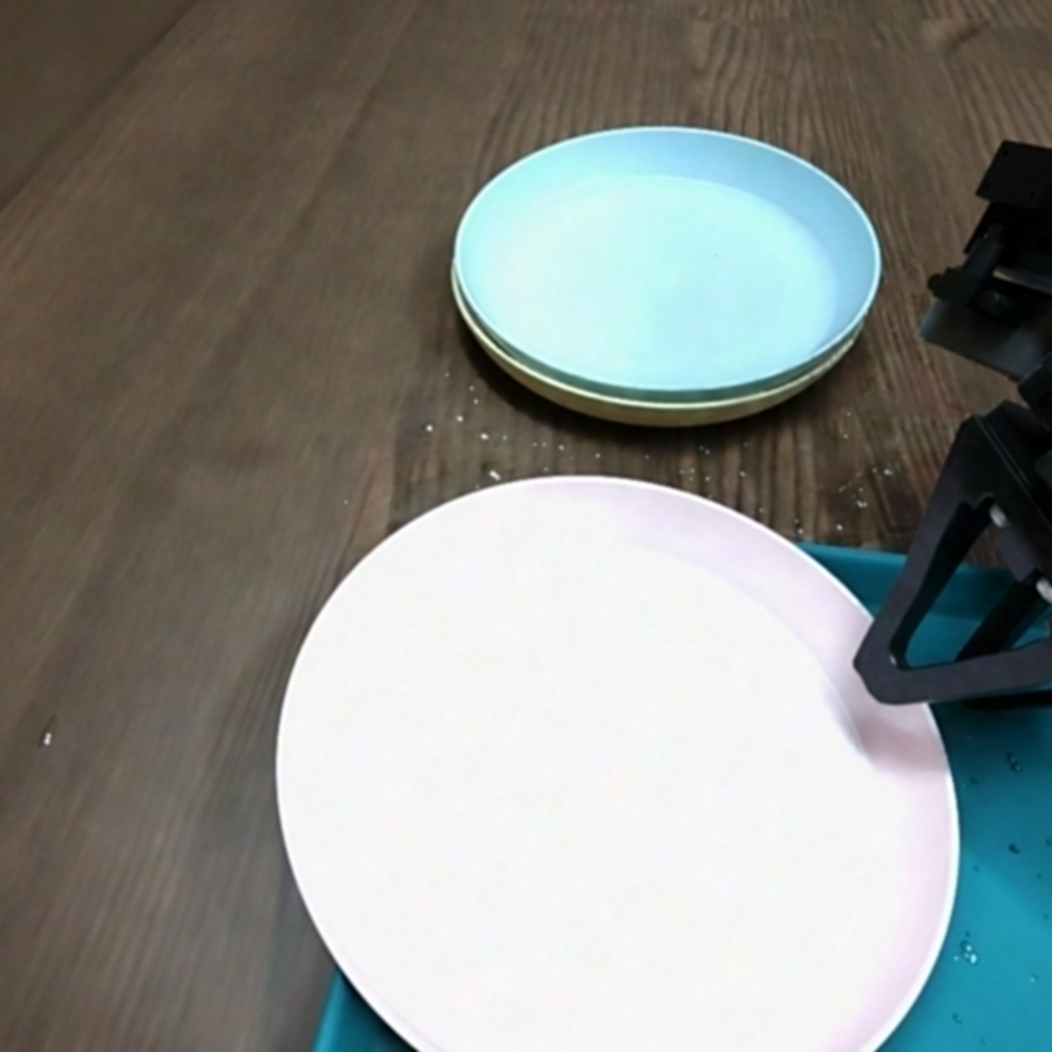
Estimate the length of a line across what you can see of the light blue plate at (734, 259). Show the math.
Actual size ≈ 18.4 cm
Edges: (456, 265), (879, 265)
Apparent size = 879 - 456 = 423 px
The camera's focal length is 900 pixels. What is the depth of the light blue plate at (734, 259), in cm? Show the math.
Distance = focal length · actual size / apparent size = 900 · 18.4 / 423 = 39.1 cm
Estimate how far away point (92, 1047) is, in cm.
23.0
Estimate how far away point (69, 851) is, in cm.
26.2
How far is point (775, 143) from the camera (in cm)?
51.9
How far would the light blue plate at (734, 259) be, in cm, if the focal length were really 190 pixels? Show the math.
Distance = focal length · actual size / apparent size = 190 · 18.4 / 423 = 8.3 cm
